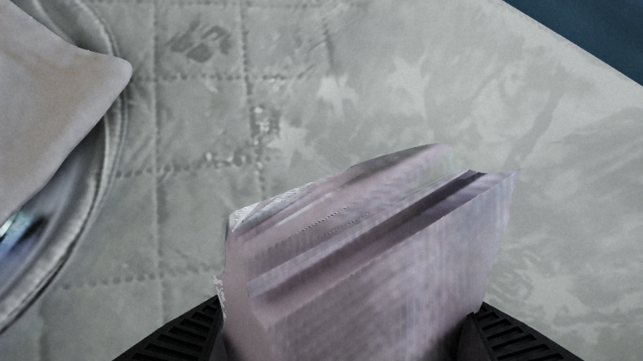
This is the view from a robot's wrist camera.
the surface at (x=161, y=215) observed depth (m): 0.297
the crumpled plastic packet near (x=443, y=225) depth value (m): 0.155
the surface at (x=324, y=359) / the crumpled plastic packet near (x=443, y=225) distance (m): 0.044
